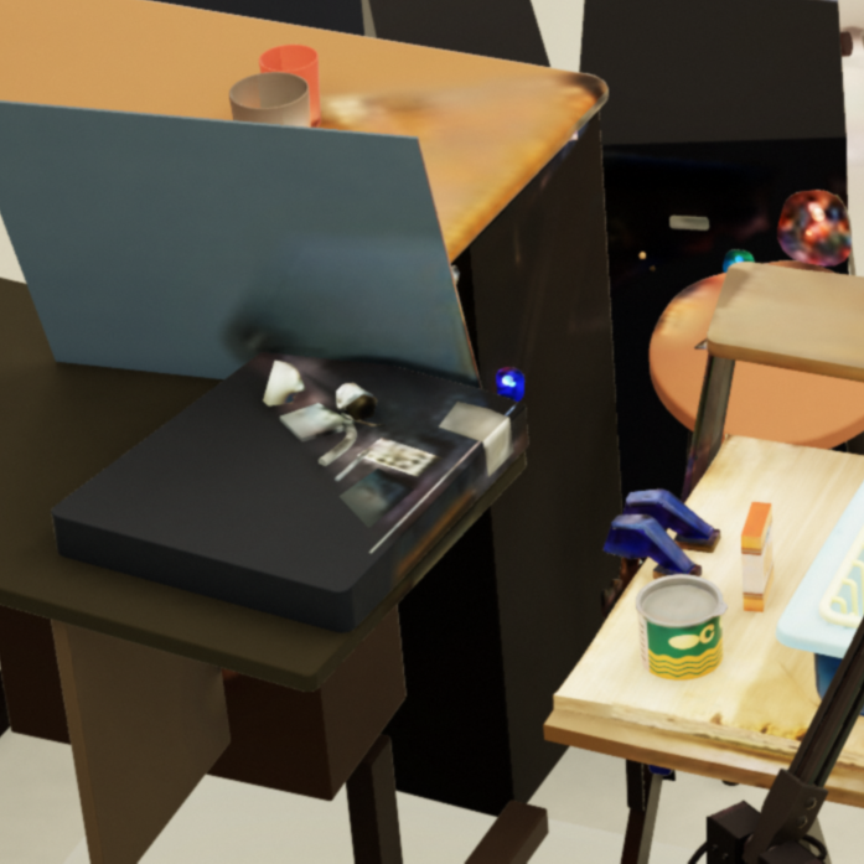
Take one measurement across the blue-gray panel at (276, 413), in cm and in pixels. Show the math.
Physical size ~ 45.4 cm
Edge pixels: (211, 119), (324, 629)
Apparent size = sqrt((324 - 211)**2 + (629 - 119)**2) = 522 px
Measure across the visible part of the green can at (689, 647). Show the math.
Physical size ~ 6.4 cm
Edge pixels: (639, 646), (723, 648)
Apparent size = sqrt((723 - 639)**2 + (648 - 646)**2) = 84 px
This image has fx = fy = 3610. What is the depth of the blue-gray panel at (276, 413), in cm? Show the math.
Depth = focal length * physical size / apparent size = 3610 * 45.4 / 522 = 314.0 cm
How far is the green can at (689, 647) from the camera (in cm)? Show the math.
Depth = focal length * physical size / apparent size = 3610 * 6.4 / 84 = 275.0 cm
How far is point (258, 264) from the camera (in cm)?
319.9
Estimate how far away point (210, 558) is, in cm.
301.2
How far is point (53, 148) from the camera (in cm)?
315.4
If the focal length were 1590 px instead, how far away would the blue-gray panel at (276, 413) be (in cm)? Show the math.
Depth = focal length * physical size / apparent size = 1590 * 45.4 / 522 = 138.3 cm
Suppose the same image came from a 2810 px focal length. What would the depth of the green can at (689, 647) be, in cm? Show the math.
Depth = focal length * physical size / apparent size = 2810 * 6.4 / 84 = 214.1 cm
